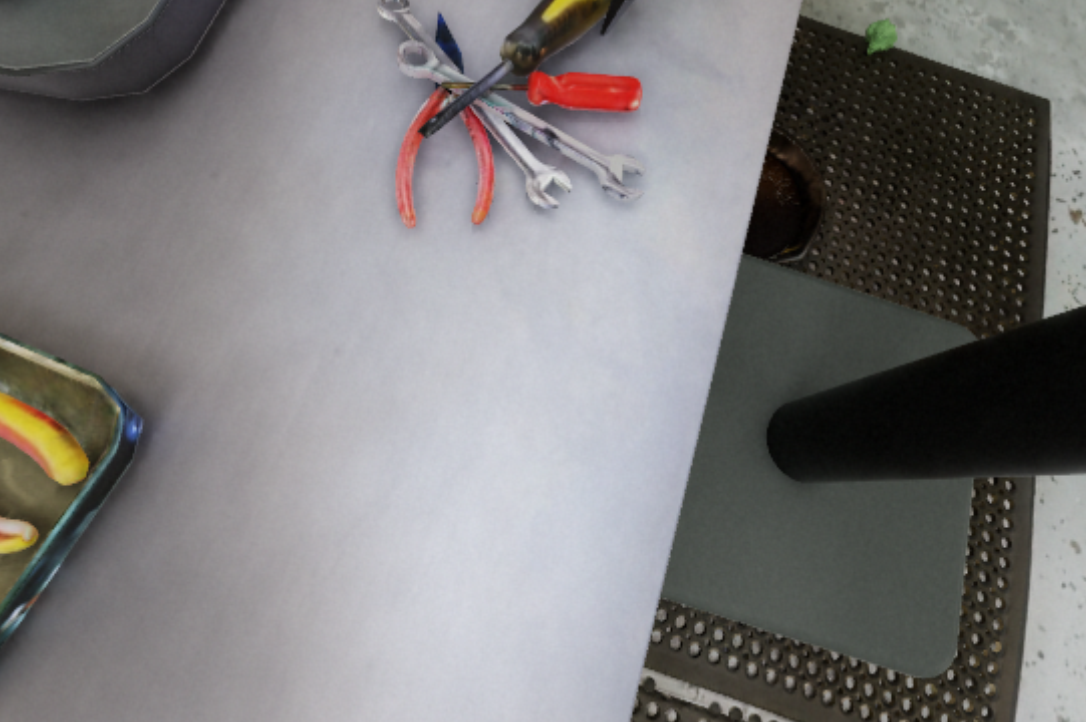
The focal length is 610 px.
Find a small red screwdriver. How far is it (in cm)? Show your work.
Pixel: (621, 93)
Edges: (494, 85), (642, 95)
Span in the image = sqrt((642 - 494)^2 + (95 - 85)^2) = 148 px
Physical span ≈ 8.6 cm
Depth = focal length * physical span / span in the image = 610 * 8.6 / 148 = 35.4 cm
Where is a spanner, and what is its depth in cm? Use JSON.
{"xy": [581, 155], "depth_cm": 34.9}
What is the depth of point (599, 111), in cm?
37.4
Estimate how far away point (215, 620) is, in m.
0.28
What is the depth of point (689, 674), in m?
1.09
